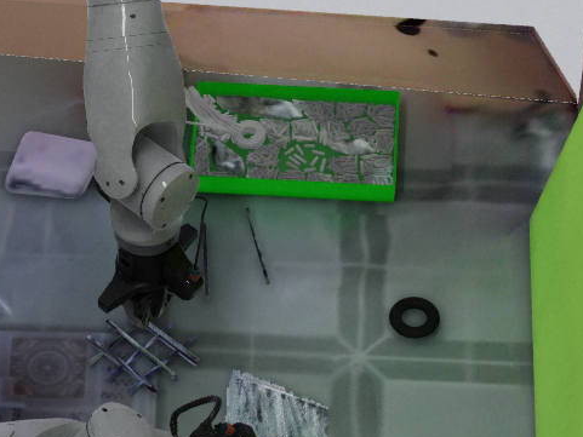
Input: How far would I have to move to get from the pale purple block at column 30, row 176 to the green tray at column 318, row 92 in a straight line, in m? Answer in JSON.
Output: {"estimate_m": 0.37}
Input: How far would I have to move to get from point column 281, row 90 to the brown board at column 365, row 46 in a straight line, in m? Answer in JSON.
Output: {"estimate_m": 0.13}
Input: How far would I have to move to get from point column 66, row 40 to point column 426, row 88 in a straight line, in m? Answer in JSON.
Output: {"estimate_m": 0.45}
Input: How far would I have to move to get from point column 332, row 22 to point column 341, row 148 in a straight line, in m? Answer in JSON.
Output: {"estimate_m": 0.16}
